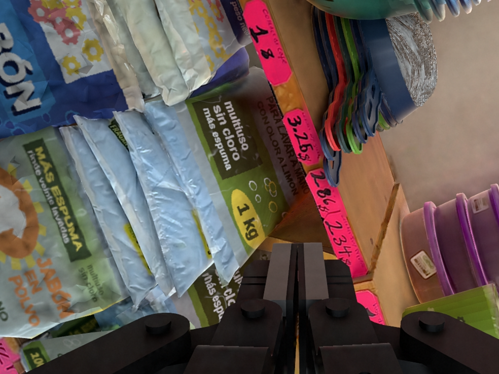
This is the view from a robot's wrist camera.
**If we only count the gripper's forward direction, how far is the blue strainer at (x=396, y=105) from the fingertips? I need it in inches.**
16.2 in

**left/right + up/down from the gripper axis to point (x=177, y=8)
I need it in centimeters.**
Left: 10.2 cm; up: 7.9 cm

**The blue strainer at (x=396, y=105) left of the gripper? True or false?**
False

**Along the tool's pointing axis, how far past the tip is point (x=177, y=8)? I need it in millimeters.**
356 mm

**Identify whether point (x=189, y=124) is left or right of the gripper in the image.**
Left

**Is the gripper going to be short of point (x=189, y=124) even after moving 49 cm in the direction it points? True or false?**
False

